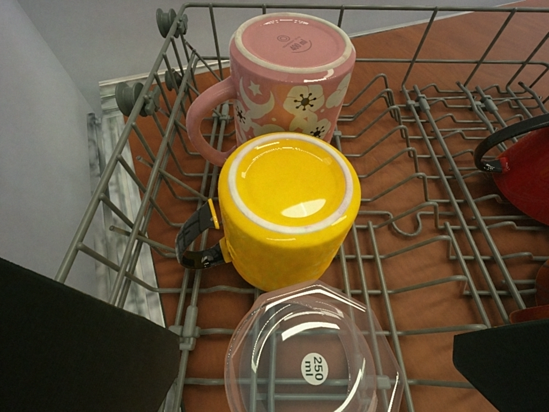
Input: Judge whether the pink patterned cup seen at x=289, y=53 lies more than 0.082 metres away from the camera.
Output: yes
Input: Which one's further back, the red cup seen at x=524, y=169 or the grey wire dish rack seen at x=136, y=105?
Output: red cup
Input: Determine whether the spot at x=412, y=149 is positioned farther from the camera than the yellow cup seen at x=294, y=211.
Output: yes
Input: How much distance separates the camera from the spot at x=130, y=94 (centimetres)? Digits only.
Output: 18.4
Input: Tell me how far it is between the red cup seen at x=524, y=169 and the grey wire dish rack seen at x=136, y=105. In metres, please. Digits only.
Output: 0.315
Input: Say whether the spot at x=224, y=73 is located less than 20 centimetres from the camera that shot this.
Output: no
